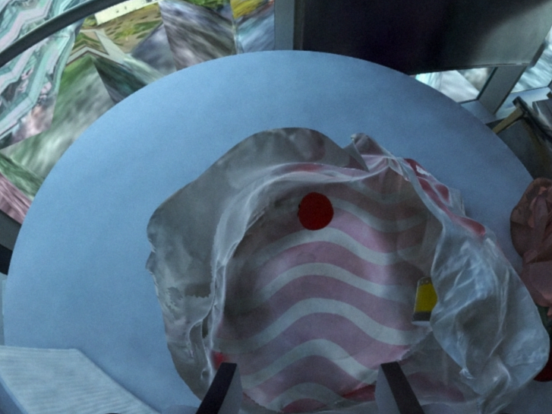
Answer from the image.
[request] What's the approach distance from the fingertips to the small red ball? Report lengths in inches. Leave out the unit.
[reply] 8.4
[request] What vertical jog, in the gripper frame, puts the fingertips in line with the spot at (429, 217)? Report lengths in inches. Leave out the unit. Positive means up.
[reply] 1.3
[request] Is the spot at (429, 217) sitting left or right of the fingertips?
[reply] right
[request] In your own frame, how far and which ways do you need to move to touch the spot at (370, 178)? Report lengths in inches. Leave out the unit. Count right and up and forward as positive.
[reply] [3.5, 3.4, 11.3]
